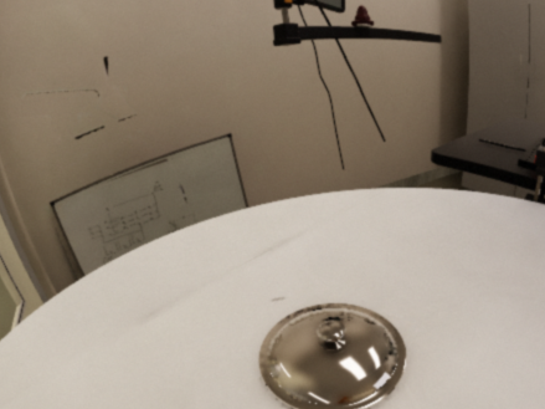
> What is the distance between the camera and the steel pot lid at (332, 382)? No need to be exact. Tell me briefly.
I'd estimate 16 cm.
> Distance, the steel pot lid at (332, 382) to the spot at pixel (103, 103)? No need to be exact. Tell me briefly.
Roughly 148 cm in a straight line.
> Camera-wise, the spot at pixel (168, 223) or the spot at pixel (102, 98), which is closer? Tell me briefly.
Closer: the spot at pixel (102, 98)
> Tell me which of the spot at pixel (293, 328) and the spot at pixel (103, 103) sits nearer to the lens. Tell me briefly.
The spot at pixel (293, 328), I think.
